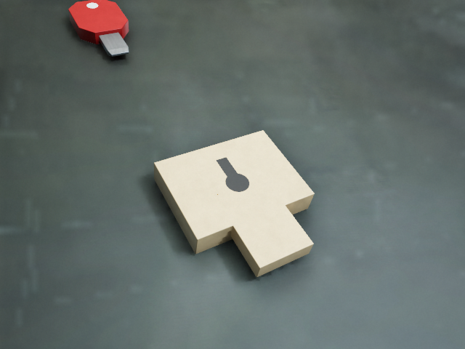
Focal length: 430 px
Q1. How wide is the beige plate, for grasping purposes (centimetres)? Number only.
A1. 5.0

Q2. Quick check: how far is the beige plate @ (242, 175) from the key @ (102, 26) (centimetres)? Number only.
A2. 11.9

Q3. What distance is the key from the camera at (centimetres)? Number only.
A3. 22.0

